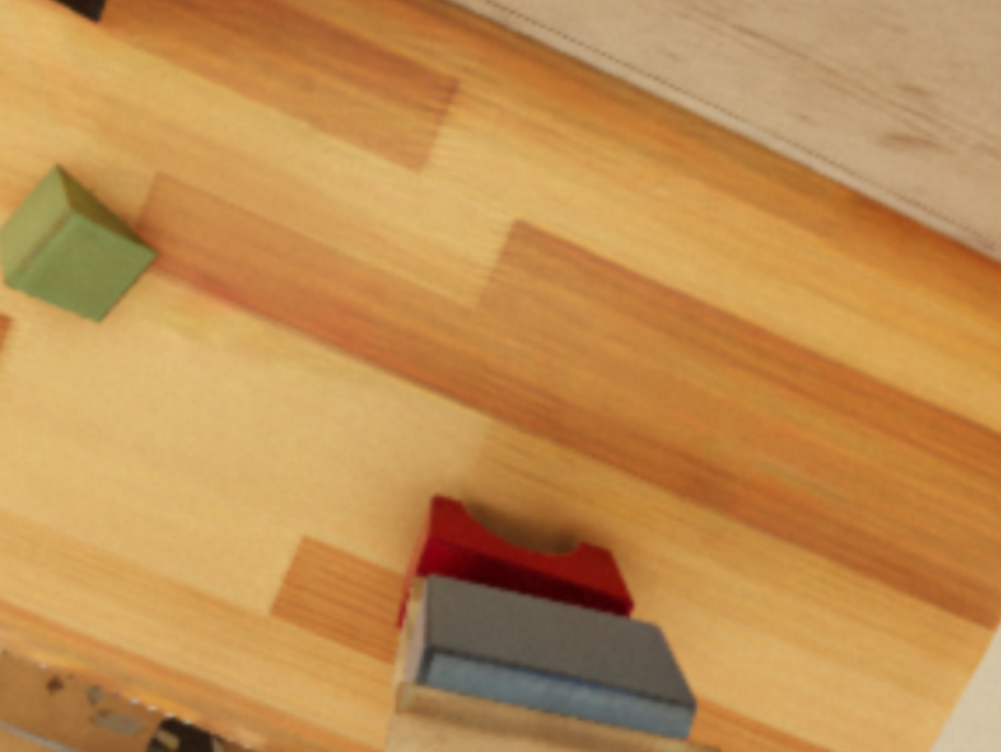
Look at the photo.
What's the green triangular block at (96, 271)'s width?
3.8 cm
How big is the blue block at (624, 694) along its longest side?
6.2 cm
